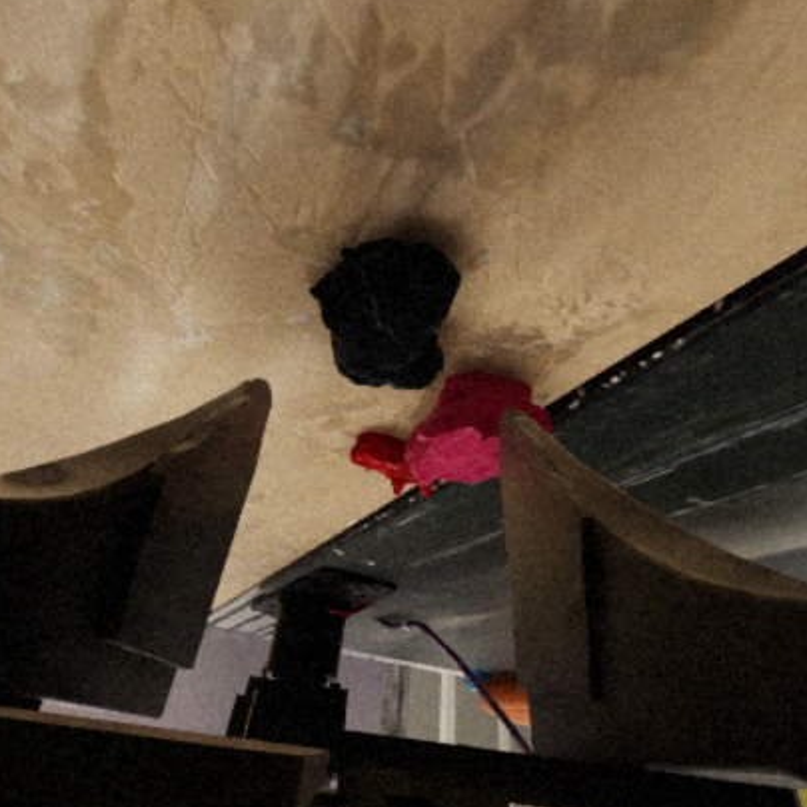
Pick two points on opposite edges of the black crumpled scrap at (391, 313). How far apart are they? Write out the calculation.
True size ≈ 3.7 cm
Edges: (319, 304), (443, 320)
Size in the image = √((443 − 319)² + (320 − 304)²) = 125 px
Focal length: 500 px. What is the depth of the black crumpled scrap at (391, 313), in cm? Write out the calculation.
Distance = focal length × true size / size in the image = 500 × 3.7 / 125 = 14.8 cm
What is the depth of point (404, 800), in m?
0.08
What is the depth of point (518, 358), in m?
0.19
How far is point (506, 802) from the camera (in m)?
0.06
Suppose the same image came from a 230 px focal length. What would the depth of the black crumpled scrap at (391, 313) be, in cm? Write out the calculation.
Distance = focal length × true size / size in the image = 230 × 3.7 / 125 = 6.8 cm
